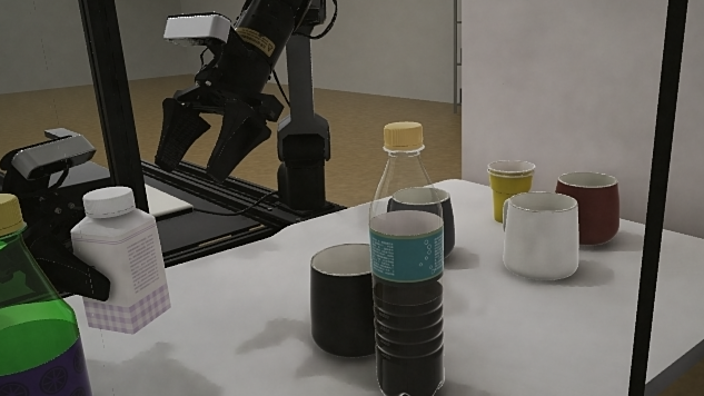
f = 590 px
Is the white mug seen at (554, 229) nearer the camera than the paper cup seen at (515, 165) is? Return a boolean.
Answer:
True
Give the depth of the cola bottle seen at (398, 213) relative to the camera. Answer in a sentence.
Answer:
It's about 459 mm away.
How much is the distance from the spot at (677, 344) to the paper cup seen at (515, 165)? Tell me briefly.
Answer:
424 mm
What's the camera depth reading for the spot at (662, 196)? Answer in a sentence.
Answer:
It's roughly 440 mm from the lens.
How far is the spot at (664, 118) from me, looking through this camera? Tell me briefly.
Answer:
Estimated at 426 mm.
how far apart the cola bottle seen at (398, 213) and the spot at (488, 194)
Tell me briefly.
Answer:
About 662 mm apart.
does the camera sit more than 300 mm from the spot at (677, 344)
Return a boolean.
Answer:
True
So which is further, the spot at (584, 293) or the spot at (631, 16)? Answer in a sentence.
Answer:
My answer is the spot at (631, 16).
